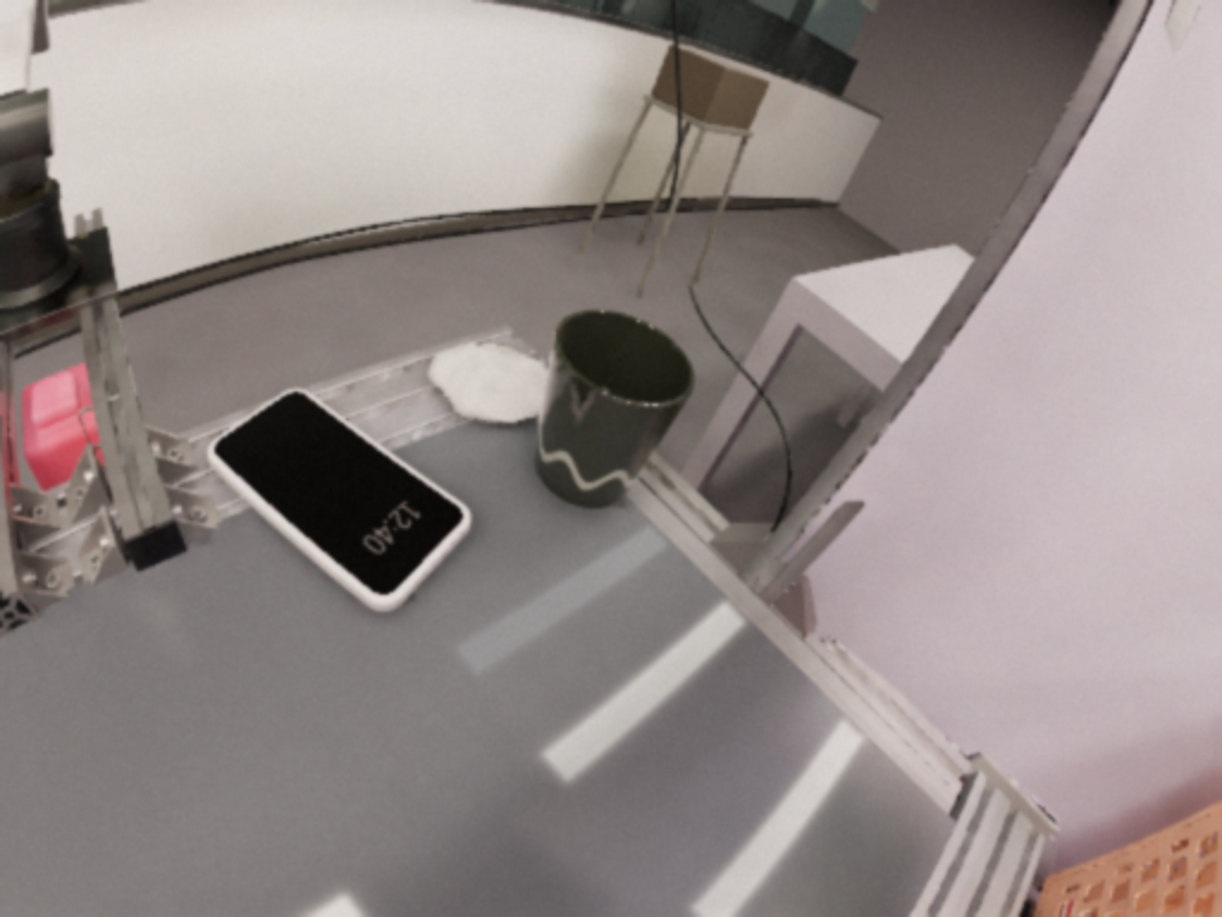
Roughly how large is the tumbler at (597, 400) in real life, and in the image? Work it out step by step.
True size ≈ 11.7 cm
Edge pixels: (545, 486), (647, 322)
Size in the image = √((647 − 545)² + (486 − 322)²) = 193 px
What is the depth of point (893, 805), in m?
0.278
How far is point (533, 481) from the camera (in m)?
0.368
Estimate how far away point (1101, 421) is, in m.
0.190
